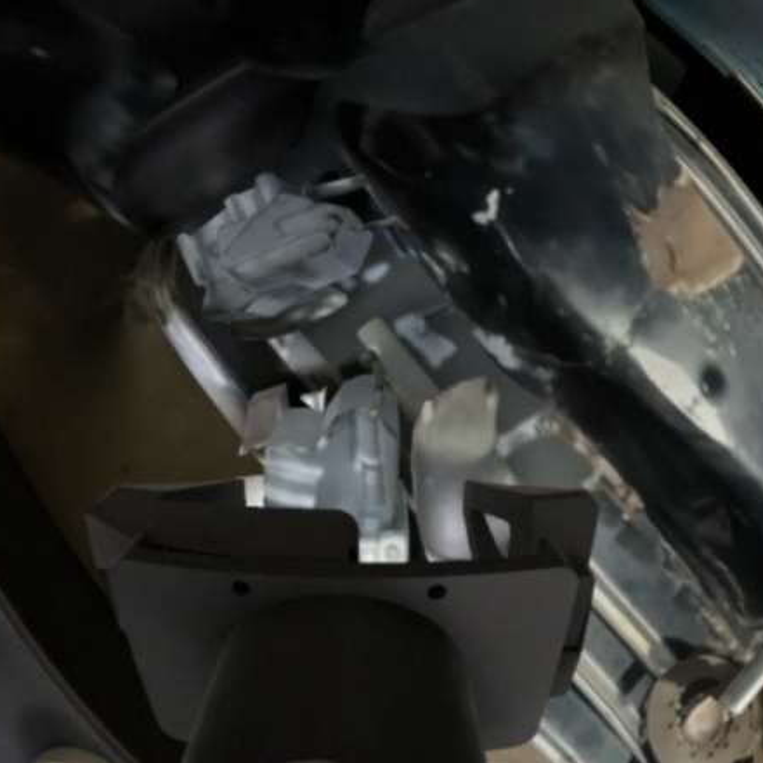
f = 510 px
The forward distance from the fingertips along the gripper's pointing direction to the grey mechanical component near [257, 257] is 4.1cm.
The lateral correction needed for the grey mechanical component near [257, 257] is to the left.
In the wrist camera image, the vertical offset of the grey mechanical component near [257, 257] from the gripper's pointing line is 9.5cm up.
